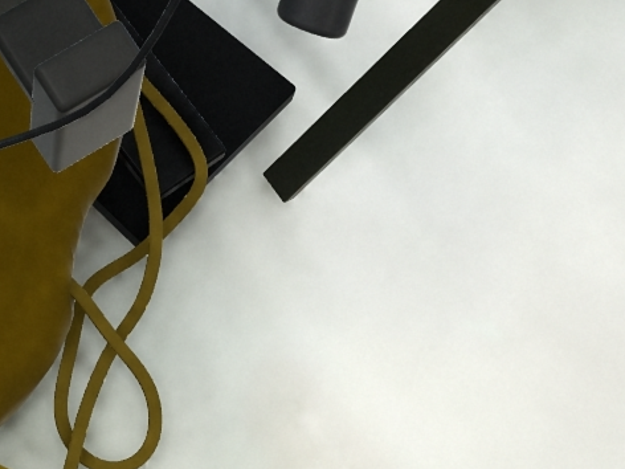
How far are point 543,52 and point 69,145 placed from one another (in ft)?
2.872

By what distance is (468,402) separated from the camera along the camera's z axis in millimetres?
2003

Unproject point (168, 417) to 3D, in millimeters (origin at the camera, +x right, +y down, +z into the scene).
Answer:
(-114, 145, 1968)

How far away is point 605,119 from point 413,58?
0.257 meters

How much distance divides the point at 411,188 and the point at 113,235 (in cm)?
24.9

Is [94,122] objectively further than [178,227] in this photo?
No

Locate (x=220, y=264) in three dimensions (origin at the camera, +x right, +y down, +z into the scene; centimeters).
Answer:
(-7.4, 2.4, 200.7)

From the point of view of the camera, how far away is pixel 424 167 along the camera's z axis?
2.050 metres

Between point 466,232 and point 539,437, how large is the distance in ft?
0.584

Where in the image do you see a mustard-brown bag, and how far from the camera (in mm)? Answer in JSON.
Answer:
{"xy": [8, 290], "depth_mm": 1835}

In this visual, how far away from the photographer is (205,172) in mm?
1975

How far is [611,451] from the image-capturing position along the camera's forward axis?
2.007m

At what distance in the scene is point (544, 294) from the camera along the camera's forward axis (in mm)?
2035

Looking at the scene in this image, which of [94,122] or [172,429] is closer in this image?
[94,122]

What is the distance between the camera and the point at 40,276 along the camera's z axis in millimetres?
1851

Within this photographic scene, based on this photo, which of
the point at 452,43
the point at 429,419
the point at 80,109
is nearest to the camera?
the point at 80,109

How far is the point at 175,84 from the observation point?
199.2 centimetres

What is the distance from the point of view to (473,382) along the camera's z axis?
2.008 m
